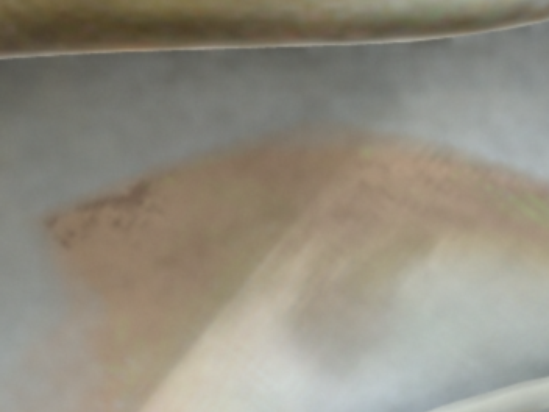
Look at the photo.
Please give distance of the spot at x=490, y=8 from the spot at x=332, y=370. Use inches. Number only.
3.2
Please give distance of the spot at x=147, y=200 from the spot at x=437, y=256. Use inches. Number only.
1.4
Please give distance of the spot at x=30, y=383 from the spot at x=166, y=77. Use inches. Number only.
1.7
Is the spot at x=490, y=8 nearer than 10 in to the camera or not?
Yes.
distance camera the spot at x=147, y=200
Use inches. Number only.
7.0
